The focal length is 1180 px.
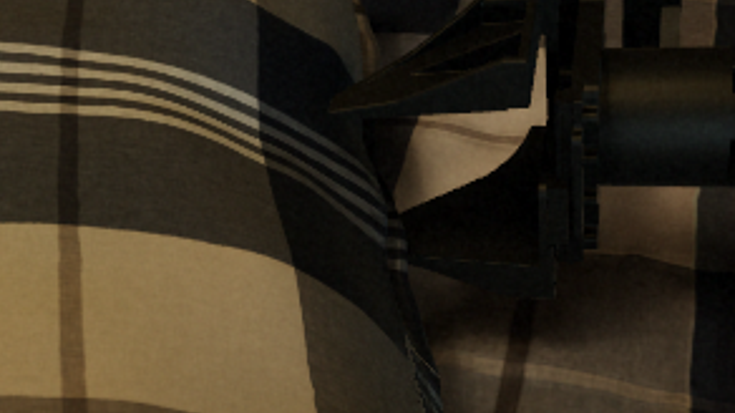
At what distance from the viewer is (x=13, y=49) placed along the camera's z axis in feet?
1.35

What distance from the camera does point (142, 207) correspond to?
369 millimetres

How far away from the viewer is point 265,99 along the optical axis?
1.499ft

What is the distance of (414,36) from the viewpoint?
689mm

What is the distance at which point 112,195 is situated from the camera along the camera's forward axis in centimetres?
36.9

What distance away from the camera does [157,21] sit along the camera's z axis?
0.45 m

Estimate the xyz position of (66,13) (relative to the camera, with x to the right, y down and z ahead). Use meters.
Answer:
(-0.114, -0.073, 0.441)

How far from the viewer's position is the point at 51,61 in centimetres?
41.4

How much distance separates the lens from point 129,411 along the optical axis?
29.9cm

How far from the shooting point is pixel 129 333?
32.2 centimetres

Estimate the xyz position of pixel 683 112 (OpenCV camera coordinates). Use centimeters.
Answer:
(12.1, -3.6, 46.7)

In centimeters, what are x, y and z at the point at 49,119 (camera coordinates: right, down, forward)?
(-10.8, -2.9, 39.1)
